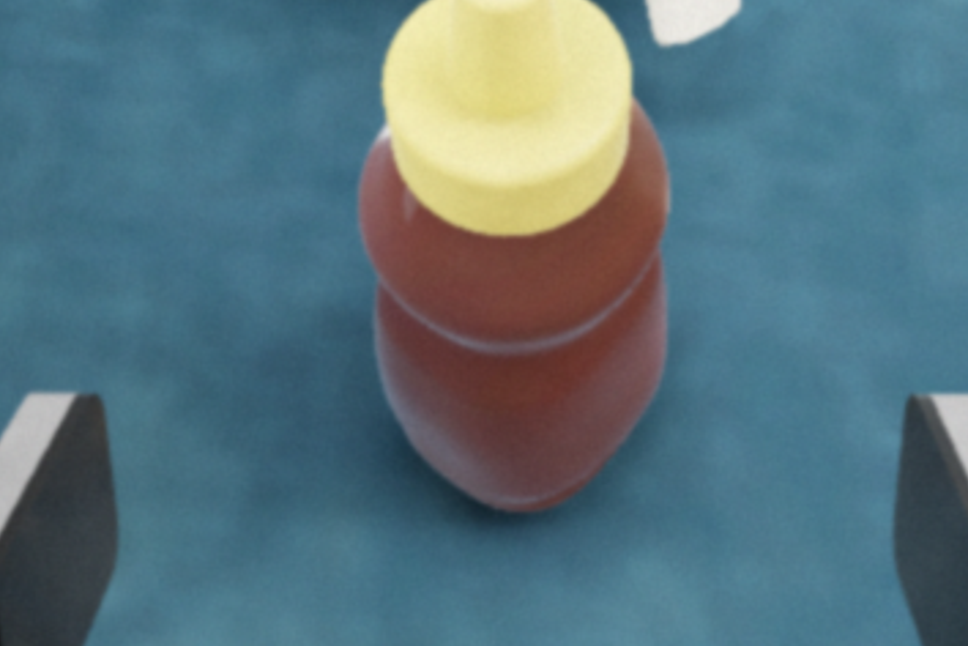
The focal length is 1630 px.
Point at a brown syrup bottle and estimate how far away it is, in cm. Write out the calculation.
Pixel: (509, 425)
Endpoints: (374, 327), (667, 294)
Span in the image = sqrt((667 - 374)^2 + (327 - 294)^2) = 295 px
True span: about 5.8 cm
Distance from the camera = focal length * true span / span in the image = 1630 * 5.8 / 295 = 32.0 cm
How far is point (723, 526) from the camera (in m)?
0.364
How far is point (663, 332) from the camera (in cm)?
34.0
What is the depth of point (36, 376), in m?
0.382
